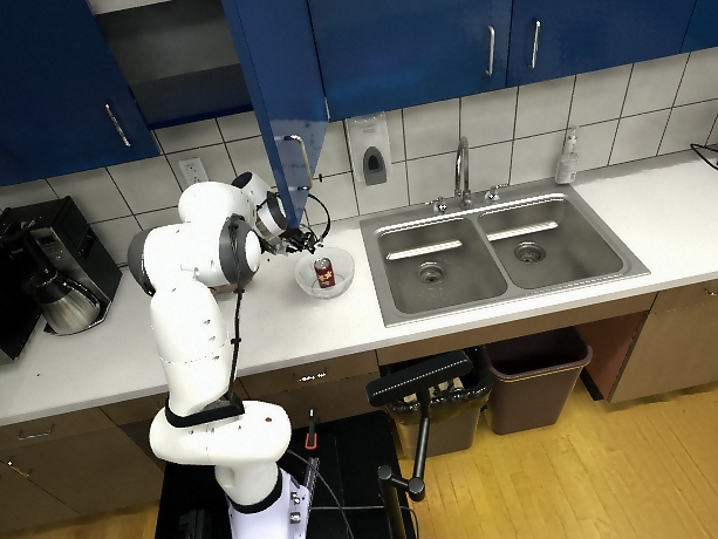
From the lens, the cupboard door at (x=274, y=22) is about 0.76 m away.
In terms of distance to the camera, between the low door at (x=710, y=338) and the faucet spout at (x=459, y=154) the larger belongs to the low door.
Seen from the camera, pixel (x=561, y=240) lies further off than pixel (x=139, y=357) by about 0.30 m.
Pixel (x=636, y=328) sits 1.60 m from the camera.
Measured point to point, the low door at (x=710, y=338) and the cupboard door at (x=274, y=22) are 1.82 m apart.
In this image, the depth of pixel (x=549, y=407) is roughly 1.84 m.
